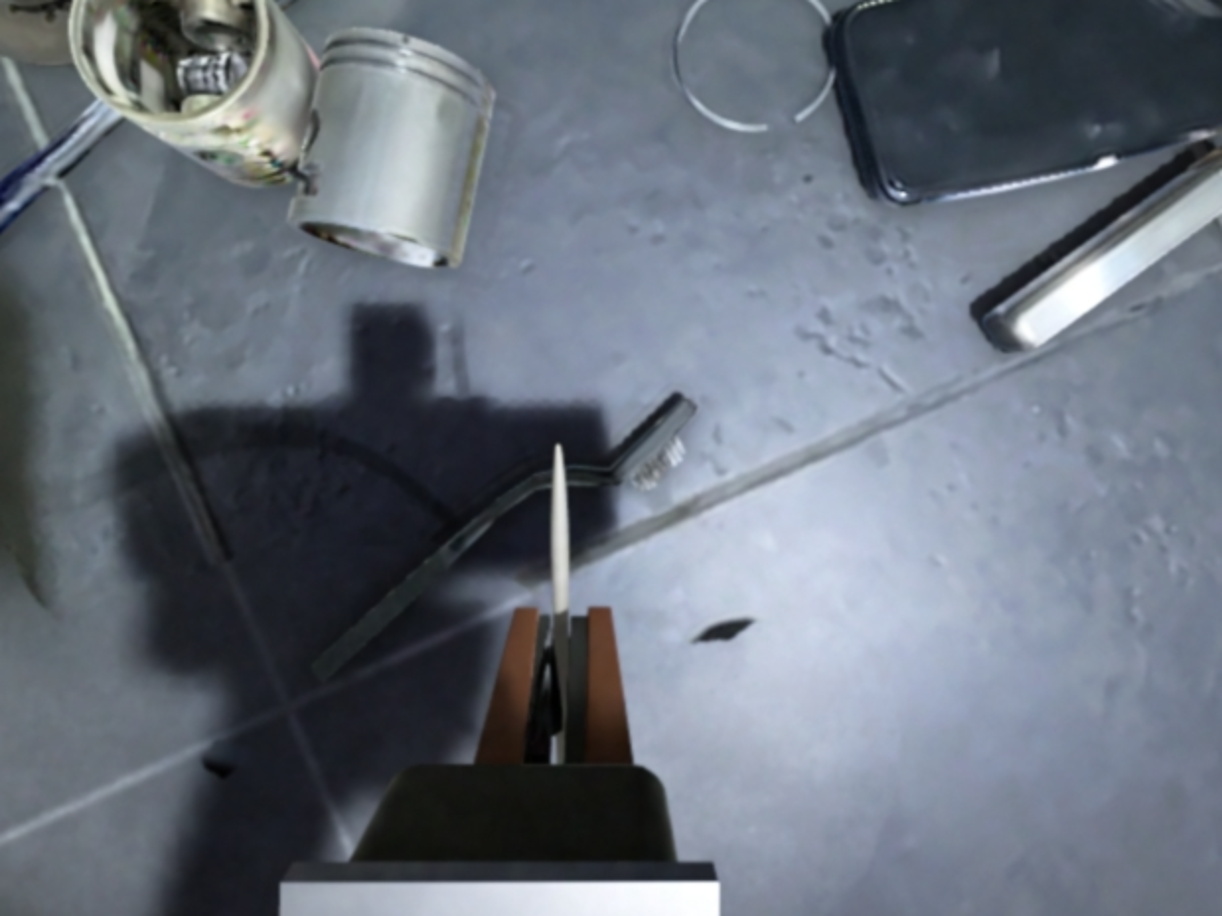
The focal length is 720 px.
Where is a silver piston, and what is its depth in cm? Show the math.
Location: (370, 135)
Opposite edges: (308, 128), (481, 165)
Size in pixels = √((481 − 308)² + (165 − 128)²) = 177 px
Physical size ≈ 5.7 cm
Depth = focal length × physical size / size in pixels = 720 × 5.7 / 177 = 23.2 cm
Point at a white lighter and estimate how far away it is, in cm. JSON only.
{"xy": [1157, 218], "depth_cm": 25.7}
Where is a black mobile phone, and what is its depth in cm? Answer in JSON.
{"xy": [1100, 48], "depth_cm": 26.8}
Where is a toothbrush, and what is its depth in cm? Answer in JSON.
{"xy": [10, 202], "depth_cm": 26.2}
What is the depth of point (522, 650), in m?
0.119
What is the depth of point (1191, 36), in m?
0.268
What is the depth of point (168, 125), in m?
0.207
